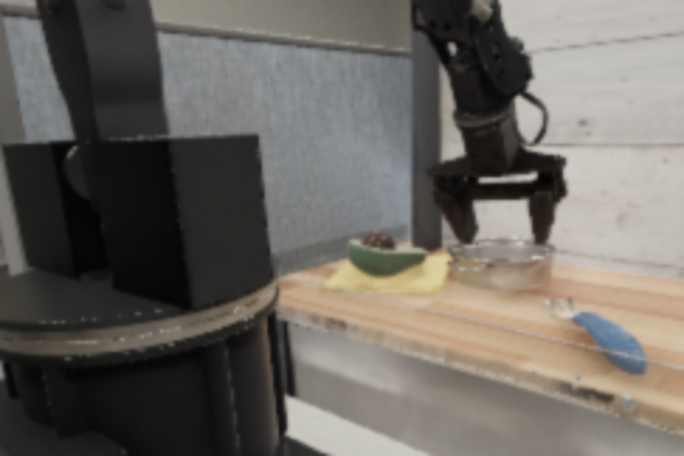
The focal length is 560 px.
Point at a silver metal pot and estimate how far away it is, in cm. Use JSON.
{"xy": [527, 271], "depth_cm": 47.5}
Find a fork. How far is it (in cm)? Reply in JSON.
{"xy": [617, 339], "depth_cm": 33.1}
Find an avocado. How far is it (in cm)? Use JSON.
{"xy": [372, 254], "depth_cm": 49.0}
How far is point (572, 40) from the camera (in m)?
0.519
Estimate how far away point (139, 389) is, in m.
0.167
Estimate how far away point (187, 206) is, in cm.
15.0
